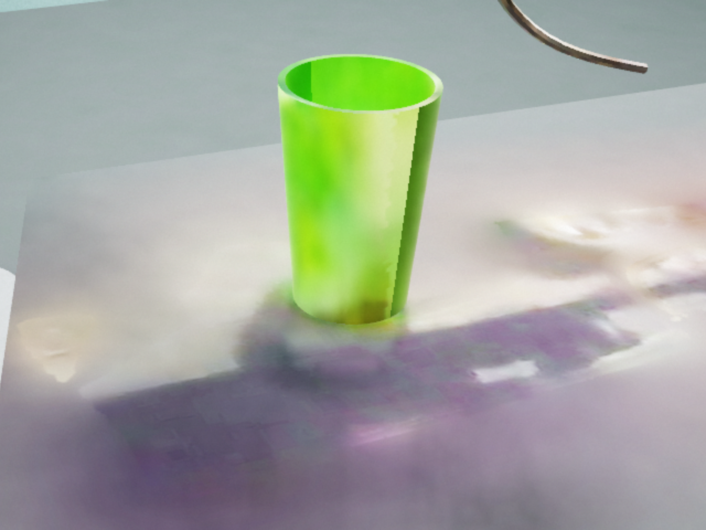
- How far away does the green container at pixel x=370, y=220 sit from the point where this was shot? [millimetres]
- Maybe 704 mm.
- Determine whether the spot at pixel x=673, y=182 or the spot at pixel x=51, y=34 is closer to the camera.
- The closer one is the spot at pixel x=673, y=182.
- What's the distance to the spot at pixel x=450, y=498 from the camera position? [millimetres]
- Somewhere near 610 mm.
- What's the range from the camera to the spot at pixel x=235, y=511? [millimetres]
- About 596 mm from the camera.
